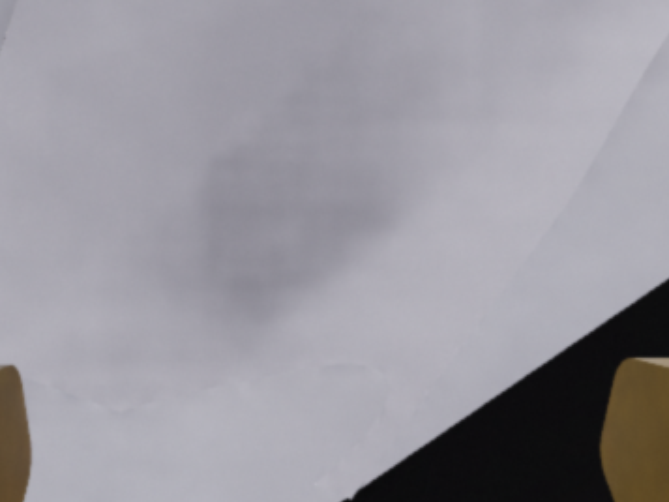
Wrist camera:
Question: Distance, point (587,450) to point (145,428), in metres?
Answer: My estimate is 0.308 m.

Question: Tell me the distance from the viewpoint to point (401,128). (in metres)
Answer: I'd estimate 0.162 m.

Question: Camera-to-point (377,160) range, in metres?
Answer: 0.165 m from the camera.

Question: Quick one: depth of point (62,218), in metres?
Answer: Looks like 0.163 m.

